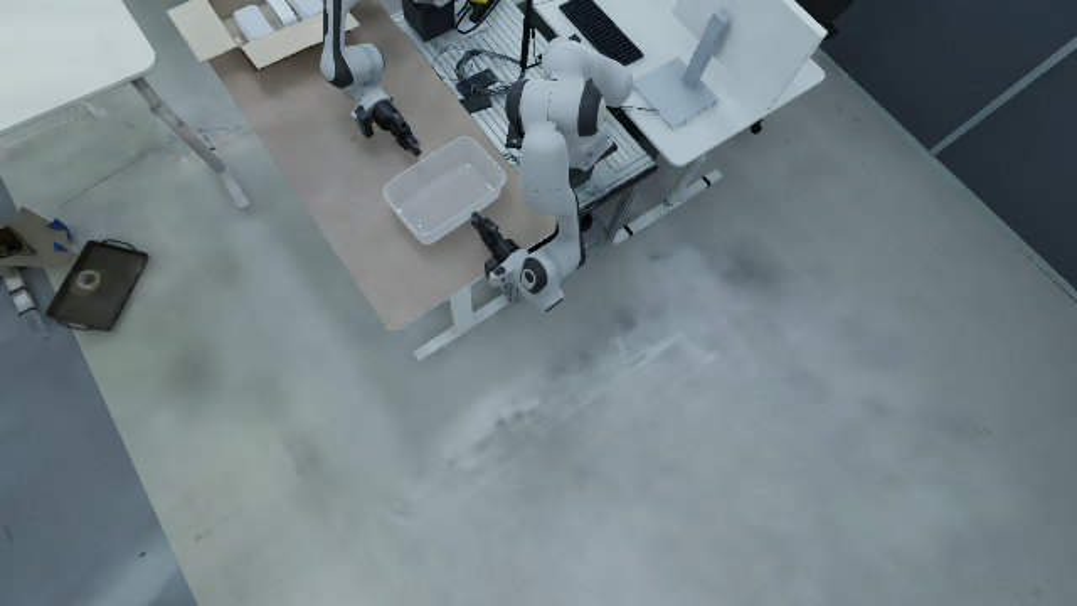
What's the translucent white plastic bin at 458,167's width, in metres? Answer: 0.22
quick check: the dark tray at 122,281 or the translucent white plastic bin at 458,167 closer to cam? Answer: translucent white plastic bin
What is the longest measurement of the translucent white plastic bin at 458,167, in metres? Answer: 0.33
From where this photo was taken, how far away is the monitor at 786,42, in metres? Answer: 1.56
Judging from the image, how far is the monitor at 786,42 from the dark tray at 122,281, in metres? Answer: 2.78
